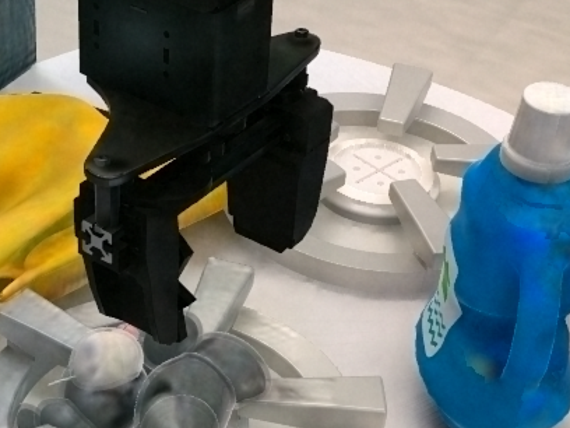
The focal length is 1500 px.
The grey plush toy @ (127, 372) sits 47.4 centimeters from the camera.
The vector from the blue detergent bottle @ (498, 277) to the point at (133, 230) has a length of 13.0 centimeters.
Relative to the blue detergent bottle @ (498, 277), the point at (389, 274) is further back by 10.1 centimeters.
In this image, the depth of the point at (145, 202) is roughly 39.3 centimeters.
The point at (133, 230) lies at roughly 39.6 centimeters from the camera.
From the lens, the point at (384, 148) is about 63.3 centimeters away.
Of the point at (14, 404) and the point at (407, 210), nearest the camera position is the point at (14, 404).
